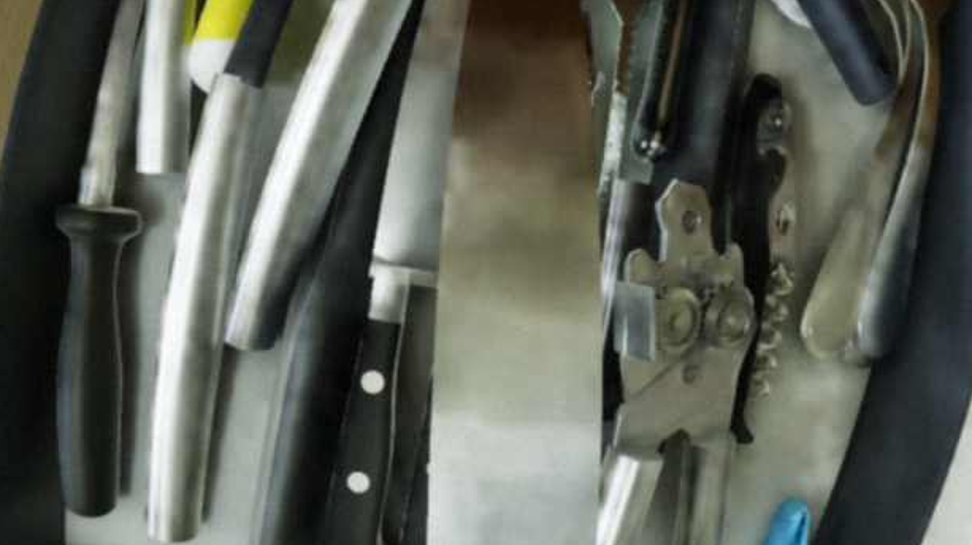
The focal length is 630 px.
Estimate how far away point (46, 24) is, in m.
0.154
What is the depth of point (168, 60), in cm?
17.9
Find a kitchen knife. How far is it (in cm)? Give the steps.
Position in the image: (538, 464)
Edge pixels: (433, 376), (602, 385)
Apparent size = sqrt((602 - 433)^2 + (385 - 376)^2) = 169 px
Real size: about 3.6 cm
Distance from the camera = focal length * real size / apparent size = 630 * 3.6 / 169 = 13.4 cm
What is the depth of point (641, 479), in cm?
16.6
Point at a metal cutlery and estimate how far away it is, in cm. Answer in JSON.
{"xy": [839, 316], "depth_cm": 19.9}
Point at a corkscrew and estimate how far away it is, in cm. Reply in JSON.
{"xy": [760, 187], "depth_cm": 19.3}
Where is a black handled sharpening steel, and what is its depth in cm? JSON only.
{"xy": [89, 385], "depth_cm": 18.5}
